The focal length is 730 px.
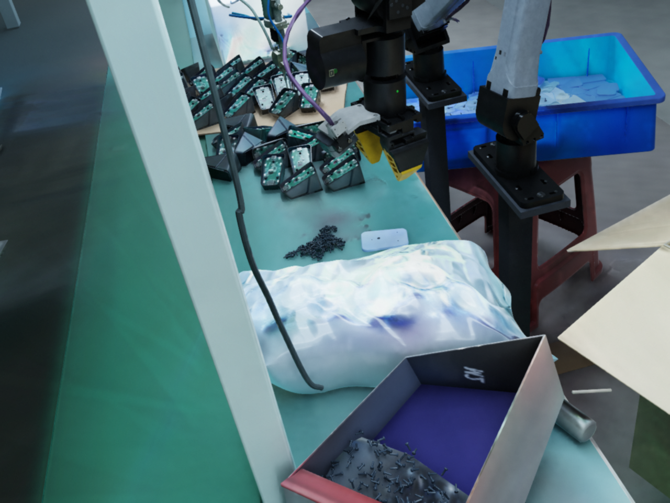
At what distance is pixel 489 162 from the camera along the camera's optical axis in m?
1.19

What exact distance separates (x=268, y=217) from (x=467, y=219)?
3.738ft

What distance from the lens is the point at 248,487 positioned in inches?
30.84

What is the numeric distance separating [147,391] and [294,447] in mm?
230

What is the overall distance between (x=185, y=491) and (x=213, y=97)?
446 millimetres

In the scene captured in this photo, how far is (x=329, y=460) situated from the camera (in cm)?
71.0

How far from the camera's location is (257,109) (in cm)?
154.8

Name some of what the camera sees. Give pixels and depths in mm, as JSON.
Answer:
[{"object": "white plastic cover", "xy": [382, 240], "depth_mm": 1093}]

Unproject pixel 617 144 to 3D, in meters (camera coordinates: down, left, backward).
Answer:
(-0.245, -0.650, -1.666)

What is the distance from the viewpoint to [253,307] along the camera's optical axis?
848 millimetres

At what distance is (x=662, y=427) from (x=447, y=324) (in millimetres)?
423

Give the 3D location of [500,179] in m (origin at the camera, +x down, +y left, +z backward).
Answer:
(-0.113, -0.260, -1.143)

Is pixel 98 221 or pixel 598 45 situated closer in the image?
pixel 98 221

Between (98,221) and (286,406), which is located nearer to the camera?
(286,406)

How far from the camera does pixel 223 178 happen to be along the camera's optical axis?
1317 millimetres

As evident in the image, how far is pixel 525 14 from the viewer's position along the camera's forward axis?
992mm

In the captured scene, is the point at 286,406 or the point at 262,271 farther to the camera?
the point at 262,271

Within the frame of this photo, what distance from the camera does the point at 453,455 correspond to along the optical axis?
724mm
